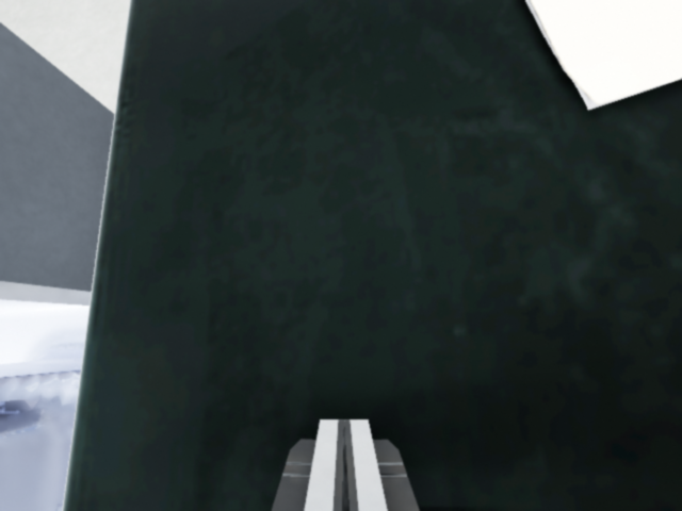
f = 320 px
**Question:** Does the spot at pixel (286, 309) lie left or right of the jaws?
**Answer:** Left

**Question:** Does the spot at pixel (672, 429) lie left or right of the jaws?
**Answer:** Right

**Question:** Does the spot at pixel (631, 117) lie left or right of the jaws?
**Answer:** Right

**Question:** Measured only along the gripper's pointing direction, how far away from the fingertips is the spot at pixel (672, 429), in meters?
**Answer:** Roughly 0.009 meters

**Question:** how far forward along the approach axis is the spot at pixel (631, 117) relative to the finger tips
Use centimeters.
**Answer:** Roughly 2.7 centimeters

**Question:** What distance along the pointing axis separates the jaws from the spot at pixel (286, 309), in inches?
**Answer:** Roughly 1.1 inches

